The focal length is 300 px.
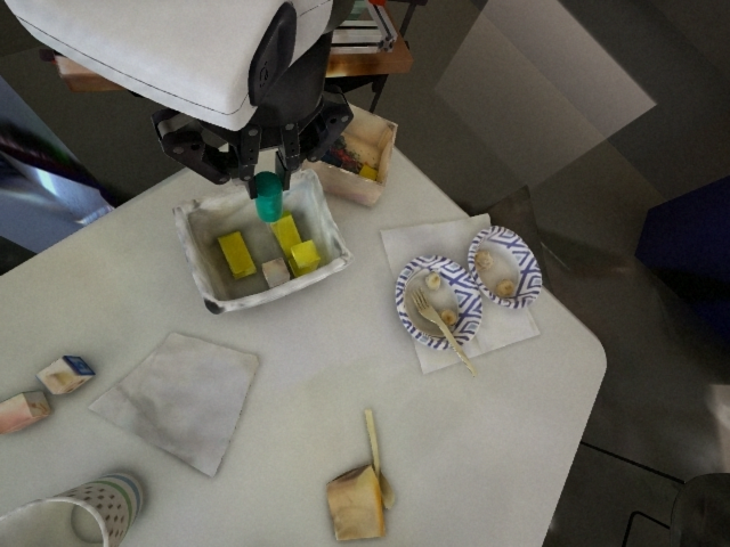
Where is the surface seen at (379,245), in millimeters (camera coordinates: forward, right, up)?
(498, 24, 47)

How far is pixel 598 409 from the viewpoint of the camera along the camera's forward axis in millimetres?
1431

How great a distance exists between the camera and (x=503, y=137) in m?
1.816

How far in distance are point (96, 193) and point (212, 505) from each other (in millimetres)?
1016

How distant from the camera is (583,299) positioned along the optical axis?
161.7 centimetres

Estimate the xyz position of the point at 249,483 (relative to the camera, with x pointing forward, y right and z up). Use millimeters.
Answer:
(351, -137, -250)

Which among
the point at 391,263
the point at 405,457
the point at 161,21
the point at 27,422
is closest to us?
the point at 161,21

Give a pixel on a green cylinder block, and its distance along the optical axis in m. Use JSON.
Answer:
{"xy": [267, 188], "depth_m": 0.285}

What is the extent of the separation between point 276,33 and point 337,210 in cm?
40.1

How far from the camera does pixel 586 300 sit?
1622mm

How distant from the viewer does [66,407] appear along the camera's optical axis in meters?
0.324

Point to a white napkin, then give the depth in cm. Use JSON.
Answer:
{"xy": [192, 416], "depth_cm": 35.1}

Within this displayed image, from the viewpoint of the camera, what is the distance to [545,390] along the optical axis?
507 millimetres

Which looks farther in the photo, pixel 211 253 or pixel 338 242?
pixel 211 253

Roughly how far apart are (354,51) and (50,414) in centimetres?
72.6

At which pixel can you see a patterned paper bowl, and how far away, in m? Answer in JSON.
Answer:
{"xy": [504, 242], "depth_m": 0.550}

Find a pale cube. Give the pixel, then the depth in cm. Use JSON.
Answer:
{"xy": [273, 268], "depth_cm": 39.8}

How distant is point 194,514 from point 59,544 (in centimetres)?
11.0

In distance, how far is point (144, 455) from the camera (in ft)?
1.086

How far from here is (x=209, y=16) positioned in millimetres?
82

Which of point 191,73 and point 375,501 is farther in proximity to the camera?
point 375,501
